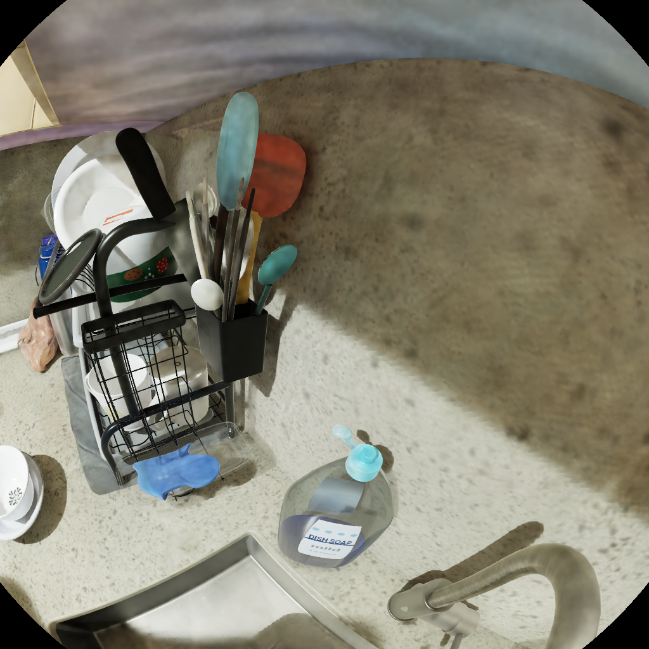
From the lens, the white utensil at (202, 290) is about 25.0 cm away.
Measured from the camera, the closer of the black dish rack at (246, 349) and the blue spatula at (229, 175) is the blue spatula.
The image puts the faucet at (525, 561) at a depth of 11.7 cm.
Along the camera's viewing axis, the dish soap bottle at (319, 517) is 23.4 cm out.
